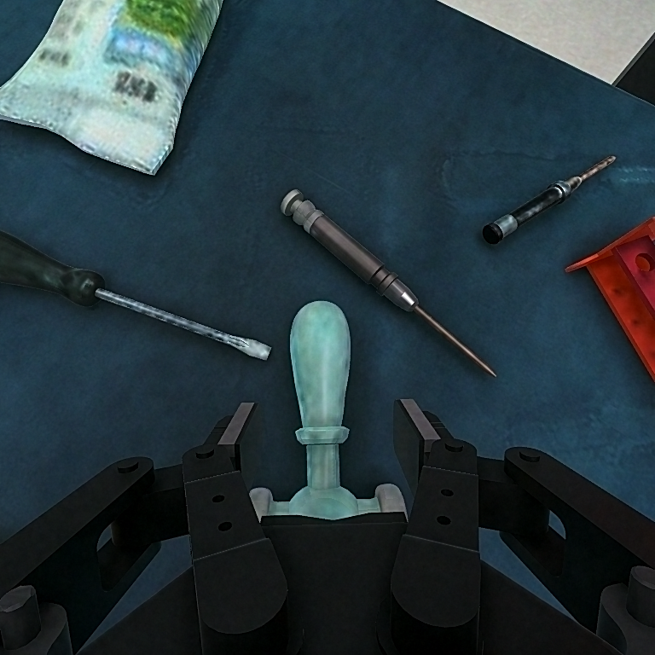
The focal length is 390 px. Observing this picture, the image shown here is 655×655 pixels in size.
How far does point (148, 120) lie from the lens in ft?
0.790

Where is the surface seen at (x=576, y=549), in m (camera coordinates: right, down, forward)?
(0.052, 0.047, 0.081)

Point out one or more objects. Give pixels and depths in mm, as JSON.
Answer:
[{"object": "small black screwdriver", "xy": [518, 217], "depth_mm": 236}]

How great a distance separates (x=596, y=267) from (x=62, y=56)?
35.7 centimetres

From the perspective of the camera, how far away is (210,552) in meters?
0.064

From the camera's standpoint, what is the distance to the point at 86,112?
24.2cm

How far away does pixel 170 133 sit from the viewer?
24.3cm

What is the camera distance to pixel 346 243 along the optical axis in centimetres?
22.5

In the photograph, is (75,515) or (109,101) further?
(109,101)

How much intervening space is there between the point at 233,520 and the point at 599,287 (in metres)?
0.253

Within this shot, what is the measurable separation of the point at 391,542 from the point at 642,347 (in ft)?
0.748

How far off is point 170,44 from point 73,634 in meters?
0.292

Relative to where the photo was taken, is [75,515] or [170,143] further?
[170,143]

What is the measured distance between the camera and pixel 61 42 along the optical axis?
0.241 m

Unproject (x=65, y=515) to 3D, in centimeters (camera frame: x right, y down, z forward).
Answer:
(-5.6, 4.0, 8.2)

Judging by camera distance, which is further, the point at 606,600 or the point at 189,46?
the point at 189,46

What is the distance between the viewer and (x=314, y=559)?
0.229 ft

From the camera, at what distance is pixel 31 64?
9.67 inches
